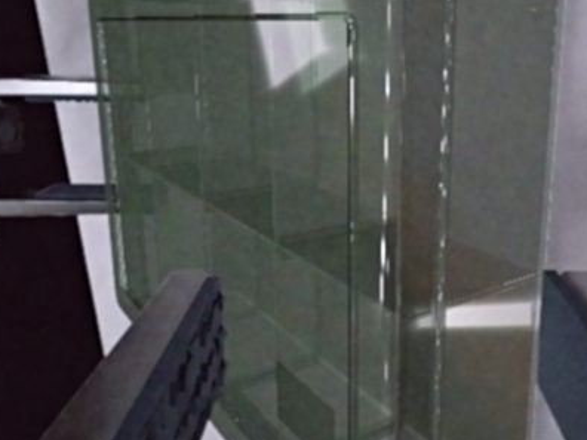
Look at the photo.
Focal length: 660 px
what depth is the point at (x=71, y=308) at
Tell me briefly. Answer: I'd estimate 1.35 m.
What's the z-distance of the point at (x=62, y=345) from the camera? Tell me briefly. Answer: It's 1.34 m away.
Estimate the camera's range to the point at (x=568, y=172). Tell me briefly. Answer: It's about 0.14 m away.
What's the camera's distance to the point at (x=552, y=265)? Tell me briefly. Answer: 0.14 m from the camera.
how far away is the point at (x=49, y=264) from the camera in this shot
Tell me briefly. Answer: 1.37 m from the camera.
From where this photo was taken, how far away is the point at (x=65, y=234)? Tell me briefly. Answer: That's 1.40 m.
